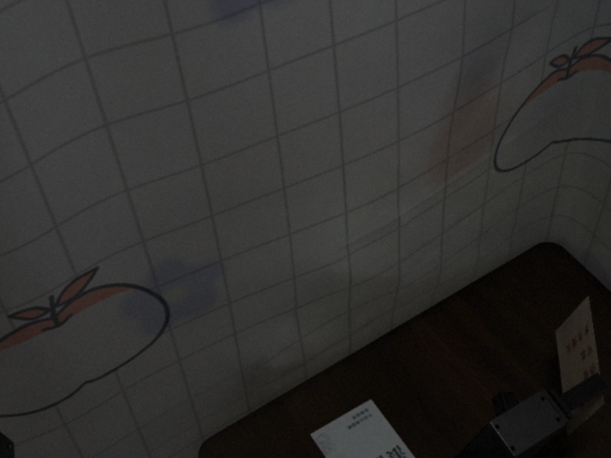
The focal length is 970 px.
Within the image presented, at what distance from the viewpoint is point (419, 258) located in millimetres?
1183

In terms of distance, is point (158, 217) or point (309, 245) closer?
point (158, 217)

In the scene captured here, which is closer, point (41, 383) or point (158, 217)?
point (158, 217)

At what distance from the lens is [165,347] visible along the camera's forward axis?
3.490ft

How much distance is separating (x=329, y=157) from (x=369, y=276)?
0.764 ft

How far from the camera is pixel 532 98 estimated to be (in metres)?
1.095

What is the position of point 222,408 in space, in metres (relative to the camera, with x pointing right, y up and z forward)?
(-0.104, -0.225, 1.224)

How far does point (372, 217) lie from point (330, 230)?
5.1cm

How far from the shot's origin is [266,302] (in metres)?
1.093

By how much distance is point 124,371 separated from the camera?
1.054m

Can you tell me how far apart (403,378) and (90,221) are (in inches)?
21.95

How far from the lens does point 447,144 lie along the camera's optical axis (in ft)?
3.425

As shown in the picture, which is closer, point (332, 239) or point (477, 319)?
point (332, 239)

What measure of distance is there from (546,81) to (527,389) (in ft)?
1.351

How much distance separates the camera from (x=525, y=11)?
975mm

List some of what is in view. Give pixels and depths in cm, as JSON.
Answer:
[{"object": "white postcard", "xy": [574, 330], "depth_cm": 118.6}]

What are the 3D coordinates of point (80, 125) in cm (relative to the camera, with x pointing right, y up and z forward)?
(-18.3, 8.4, 80.1)

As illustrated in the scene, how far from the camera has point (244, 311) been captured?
1.087 metres
